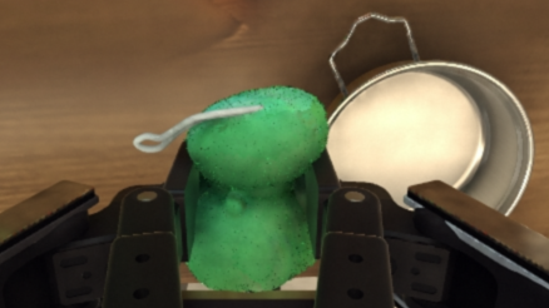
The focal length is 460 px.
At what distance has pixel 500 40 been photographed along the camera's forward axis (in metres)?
0.216

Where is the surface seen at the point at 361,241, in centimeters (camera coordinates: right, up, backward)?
(1.6, -1.6, -8.4)

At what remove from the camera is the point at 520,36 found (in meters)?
0.216

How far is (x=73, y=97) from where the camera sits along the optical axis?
0.719 feet

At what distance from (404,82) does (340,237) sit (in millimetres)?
154

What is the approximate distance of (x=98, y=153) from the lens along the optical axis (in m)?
0.232

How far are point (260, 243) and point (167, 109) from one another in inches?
4.54

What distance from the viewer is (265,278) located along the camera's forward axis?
0.429ft

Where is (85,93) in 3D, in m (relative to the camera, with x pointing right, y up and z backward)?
(-0.093, 0.030, -0.219)

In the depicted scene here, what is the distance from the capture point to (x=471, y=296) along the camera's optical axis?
99 mm

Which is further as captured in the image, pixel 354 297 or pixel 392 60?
pixel 392 60

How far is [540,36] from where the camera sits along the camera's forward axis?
0.216 metres

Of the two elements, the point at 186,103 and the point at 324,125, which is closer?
the point at 324,125

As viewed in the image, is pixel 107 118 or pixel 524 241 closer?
pixel 524 241

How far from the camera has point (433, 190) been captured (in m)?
0.104

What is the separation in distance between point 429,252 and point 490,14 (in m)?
0.155

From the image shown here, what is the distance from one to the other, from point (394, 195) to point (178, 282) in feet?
0.624
